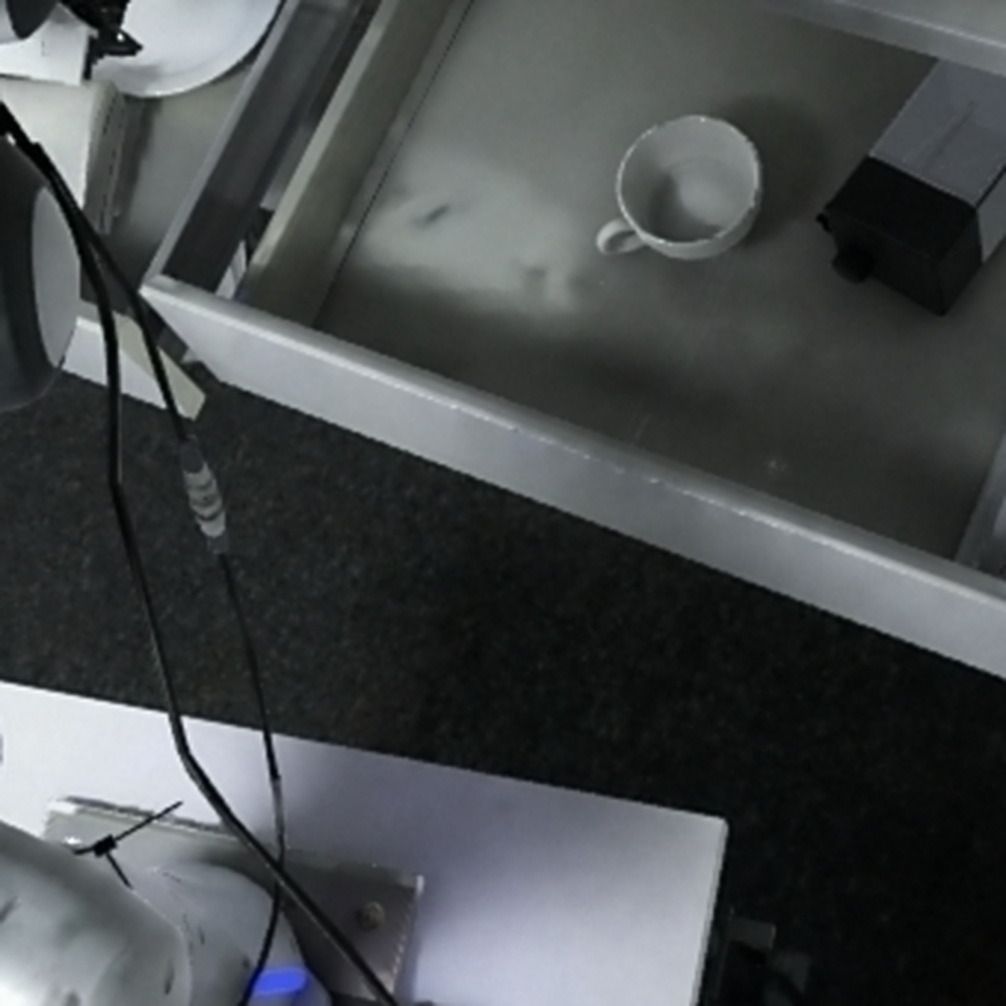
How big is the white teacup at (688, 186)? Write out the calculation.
Physical size ~ 9.7 cm
Edges: (618, 182), (760, 192)
Apparent size = sqrt((760 - 618)**2 + (192 - 182)**2) = 142 px
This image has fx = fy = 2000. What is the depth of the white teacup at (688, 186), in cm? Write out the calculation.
Distance = focal length * physical size / apparent size = 2000 * 9.7 / 142 = 136.6 cm
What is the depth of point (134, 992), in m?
0.853
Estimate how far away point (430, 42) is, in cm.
147.9
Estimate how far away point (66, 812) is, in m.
1.279
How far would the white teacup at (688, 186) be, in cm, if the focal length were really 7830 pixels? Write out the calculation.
Distance = focal length * physical size / apparent size = 7830 * 9.7 / 142 = 534.9 cm
